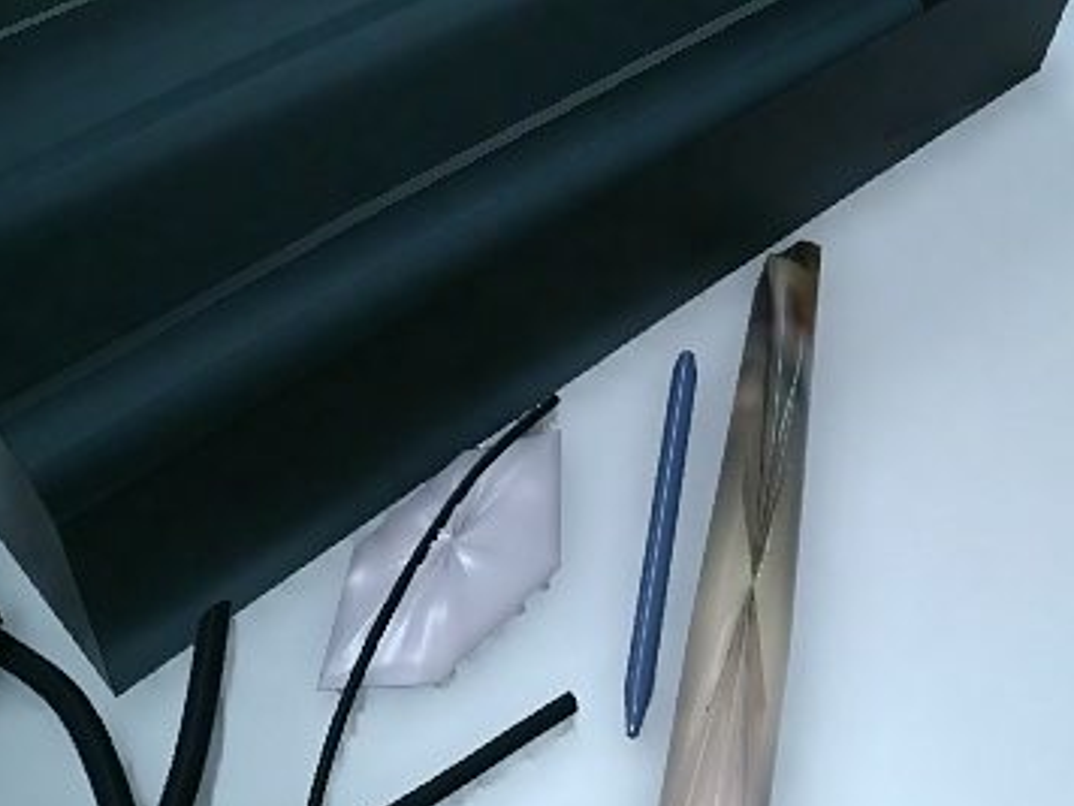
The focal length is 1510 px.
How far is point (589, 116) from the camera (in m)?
0.269
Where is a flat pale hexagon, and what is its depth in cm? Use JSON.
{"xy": [472, 547], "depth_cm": 27.1}
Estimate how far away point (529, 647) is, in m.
0.270
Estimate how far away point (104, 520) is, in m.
0.223
